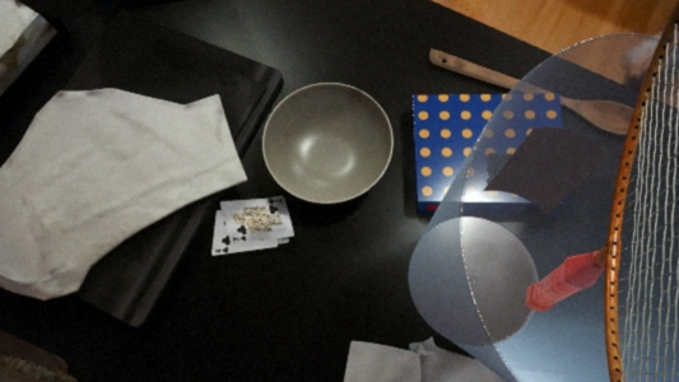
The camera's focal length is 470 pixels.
The true length of the playing card @ [259, 215], not its pixel size, is 8.3cm.
The gray bowl @ [310, 150] measures 16.8cm across.
Side to side, the width of the playing card @ [259, 215] is about 5.6cm.
Between the white cloth @ [101, 164] and the black tray @ [5, 103], the one that comes first in depth is the white cloth.
